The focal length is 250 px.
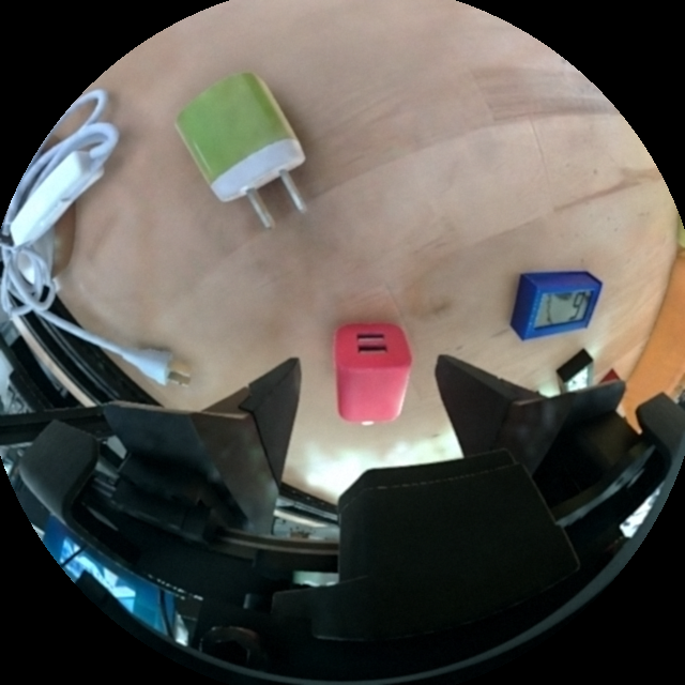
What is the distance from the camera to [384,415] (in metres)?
0.115

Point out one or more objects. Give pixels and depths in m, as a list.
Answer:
- blue digital timer [539, 293]: 0.092 m
- pink red adapter [365, 386]: 0.101 m

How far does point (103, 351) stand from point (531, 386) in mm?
348

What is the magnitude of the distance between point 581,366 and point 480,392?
0.151m

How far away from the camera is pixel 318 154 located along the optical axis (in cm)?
7.3

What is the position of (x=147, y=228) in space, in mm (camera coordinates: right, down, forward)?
(-94, -55, 85)

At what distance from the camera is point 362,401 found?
108mm

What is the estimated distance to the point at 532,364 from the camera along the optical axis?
0.143m

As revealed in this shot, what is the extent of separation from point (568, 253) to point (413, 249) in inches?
3.77

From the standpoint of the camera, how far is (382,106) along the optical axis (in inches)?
2.38

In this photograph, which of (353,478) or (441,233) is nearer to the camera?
(441,233)

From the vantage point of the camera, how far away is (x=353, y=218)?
3.55 inches

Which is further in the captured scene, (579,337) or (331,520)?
(331,520)

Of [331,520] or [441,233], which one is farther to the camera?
[331,520]

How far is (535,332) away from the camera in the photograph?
10.6 cm

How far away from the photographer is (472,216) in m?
0.087

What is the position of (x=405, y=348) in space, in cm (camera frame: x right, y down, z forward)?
(2.7, 0.3, 10.5)

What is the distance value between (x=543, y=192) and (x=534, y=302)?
5.5 cm
